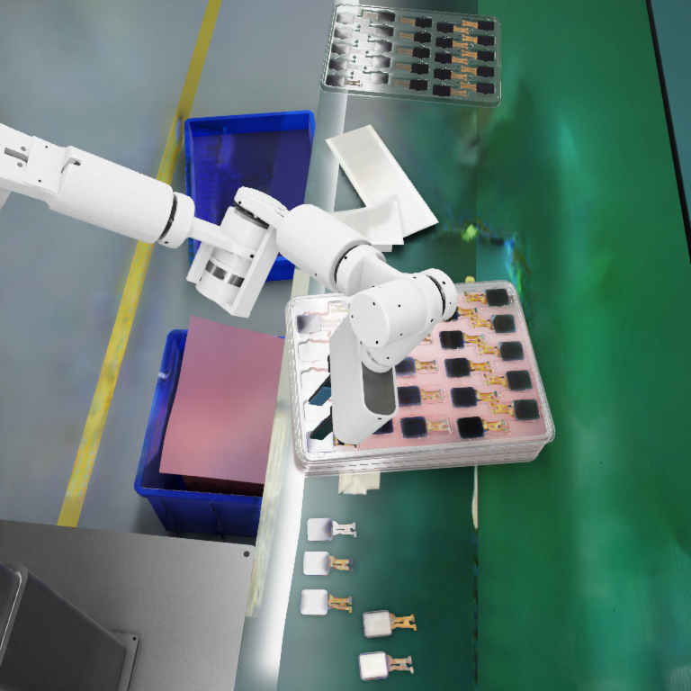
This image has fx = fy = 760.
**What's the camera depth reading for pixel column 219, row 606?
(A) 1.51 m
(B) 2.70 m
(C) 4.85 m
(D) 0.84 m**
A

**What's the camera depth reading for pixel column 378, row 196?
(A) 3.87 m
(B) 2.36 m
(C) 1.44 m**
C

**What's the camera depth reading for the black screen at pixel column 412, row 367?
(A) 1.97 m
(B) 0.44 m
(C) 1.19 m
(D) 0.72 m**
C

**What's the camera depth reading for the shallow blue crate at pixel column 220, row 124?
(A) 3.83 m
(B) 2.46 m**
B

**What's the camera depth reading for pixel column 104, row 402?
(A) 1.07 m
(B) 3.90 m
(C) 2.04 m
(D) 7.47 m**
C

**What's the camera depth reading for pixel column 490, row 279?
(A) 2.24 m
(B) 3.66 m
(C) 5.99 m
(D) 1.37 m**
D

